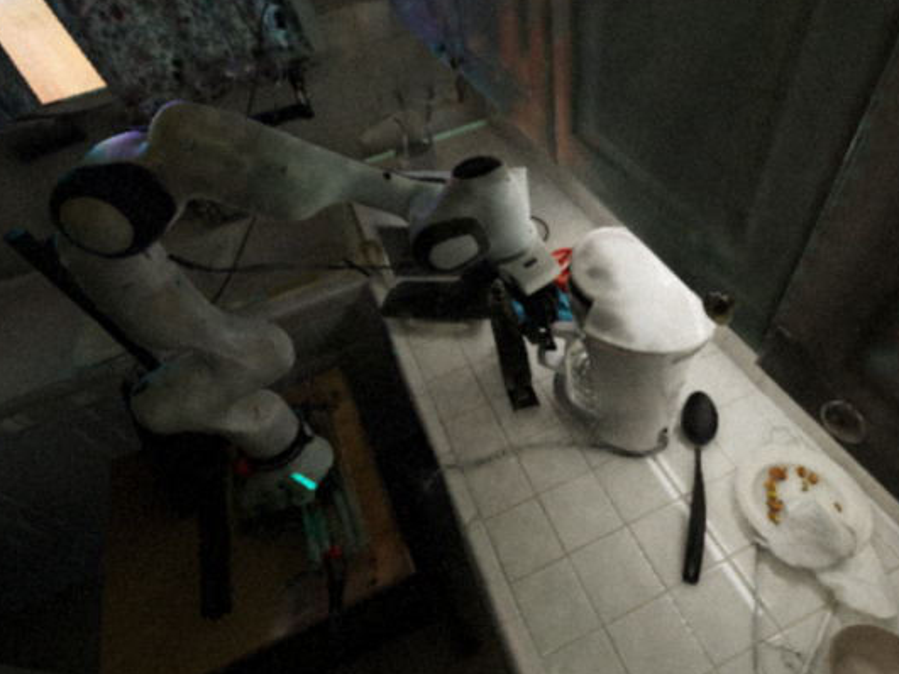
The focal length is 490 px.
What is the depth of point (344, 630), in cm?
133.7
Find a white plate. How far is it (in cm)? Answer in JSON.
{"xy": [847, 495], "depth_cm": 77.6}
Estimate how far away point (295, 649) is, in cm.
128.8
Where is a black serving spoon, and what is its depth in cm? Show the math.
Position in the image: (693, 544)
Opposite edges: (691, 584), (702, 469)
Apparent size = √((702 - 691)² + (584 - 469)²) = 116 px
Physical size ≈ 18.0 cm
Distance from the camera = focal length × physical size / apparent size = 490 × 18.0 / 116 = 76.0 cm
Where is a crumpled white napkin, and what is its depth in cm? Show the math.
Position in the image: (799, 539)
Opposite edges: (819, 580), (854, 532)
Apparent size = √((854 - 819)² + (580 - 532)²) = 59 px
Physical size ≈ 8.9 cm
Distance from the camera = focal length × physical size / apparent size = 490 × 8.9 / 59 = 73.9 cm
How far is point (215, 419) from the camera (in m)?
0.811
